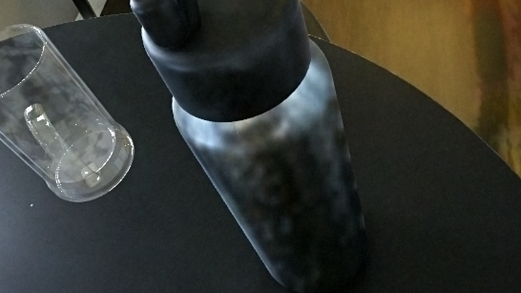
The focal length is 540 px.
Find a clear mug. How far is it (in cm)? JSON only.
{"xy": [56, 100], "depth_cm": 44.0}
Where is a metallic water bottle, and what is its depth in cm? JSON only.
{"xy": [298, 228], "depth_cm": 32.5}
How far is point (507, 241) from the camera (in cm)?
40.6
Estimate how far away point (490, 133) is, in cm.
133.1
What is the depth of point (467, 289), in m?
0.395
